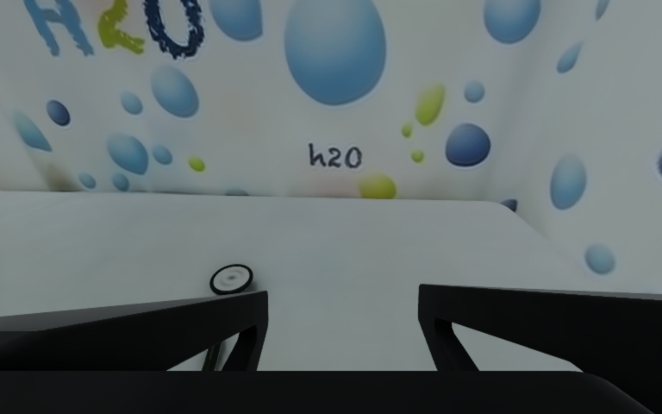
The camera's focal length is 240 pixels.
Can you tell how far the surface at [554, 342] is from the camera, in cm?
I'd estimate 3.9 centimetres.
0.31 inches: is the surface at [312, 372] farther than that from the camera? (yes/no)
Yes
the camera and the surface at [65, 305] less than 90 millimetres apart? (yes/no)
No
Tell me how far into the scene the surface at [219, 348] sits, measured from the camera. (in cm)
Close to 16.3 centimetres.
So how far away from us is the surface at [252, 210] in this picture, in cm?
About 34.0 centimetres.
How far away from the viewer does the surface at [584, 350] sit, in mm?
About 35 millimetres from the camera.
